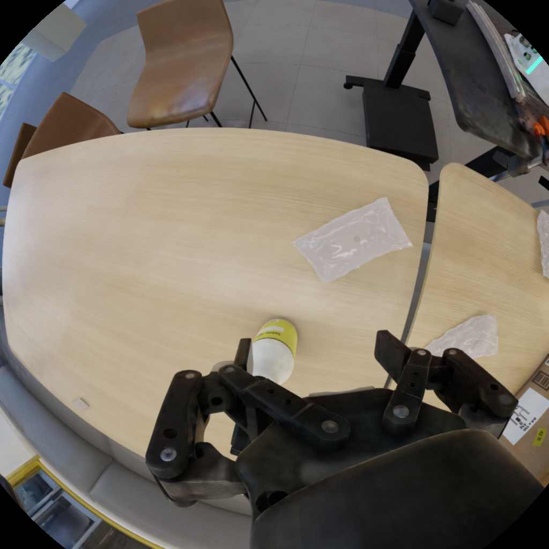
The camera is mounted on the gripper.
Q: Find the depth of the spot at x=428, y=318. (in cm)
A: 38.2
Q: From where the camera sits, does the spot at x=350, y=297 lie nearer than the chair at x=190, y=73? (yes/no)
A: yes
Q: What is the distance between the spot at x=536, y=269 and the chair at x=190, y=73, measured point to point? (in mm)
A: 1310
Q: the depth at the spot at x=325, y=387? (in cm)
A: 41.7
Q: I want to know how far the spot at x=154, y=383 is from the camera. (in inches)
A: 18.3
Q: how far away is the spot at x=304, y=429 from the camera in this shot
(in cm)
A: 6.1
